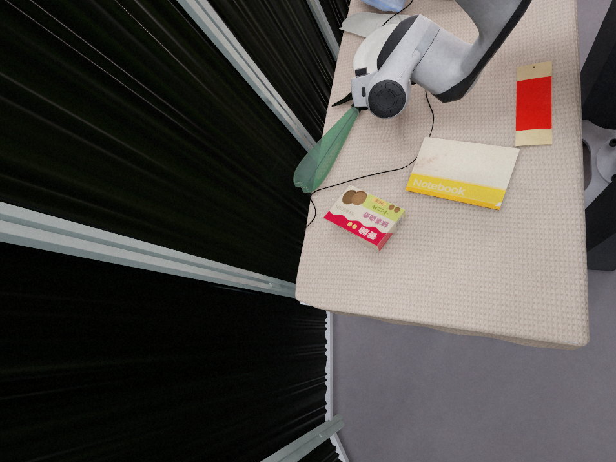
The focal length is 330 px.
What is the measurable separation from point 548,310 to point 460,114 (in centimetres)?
50.1

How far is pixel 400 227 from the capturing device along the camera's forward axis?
842mm

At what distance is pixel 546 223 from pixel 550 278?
0.118 meters

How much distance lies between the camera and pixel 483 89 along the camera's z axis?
2.800 feet

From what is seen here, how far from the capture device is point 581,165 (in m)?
0.723

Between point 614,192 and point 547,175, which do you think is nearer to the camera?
point 547,175

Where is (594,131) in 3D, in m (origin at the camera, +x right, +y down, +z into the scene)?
(1.001, -0.345, 1.185)

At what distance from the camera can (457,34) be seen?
3.038ft

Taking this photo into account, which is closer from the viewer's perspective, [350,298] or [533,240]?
[533,240]

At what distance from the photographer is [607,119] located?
119.1 cm

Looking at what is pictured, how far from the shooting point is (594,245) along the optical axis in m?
0.978

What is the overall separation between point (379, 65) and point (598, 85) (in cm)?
86.9

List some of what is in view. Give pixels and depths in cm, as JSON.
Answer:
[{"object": "green spray bottle", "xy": [325, 156], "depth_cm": 91.4}, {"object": "notebook", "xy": [469, 176], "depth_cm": 79.9}, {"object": "red paper strip", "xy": [535, 109], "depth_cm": 78.5}]

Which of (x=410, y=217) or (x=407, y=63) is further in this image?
(x=410, y=217)

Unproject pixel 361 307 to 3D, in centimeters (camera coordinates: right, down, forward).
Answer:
(13.6, 19.1, 82.7)

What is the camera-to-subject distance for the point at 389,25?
0.994 meters

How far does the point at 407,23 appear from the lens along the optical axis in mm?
594

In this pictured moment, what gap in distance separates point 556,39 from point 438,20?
0.989 feet
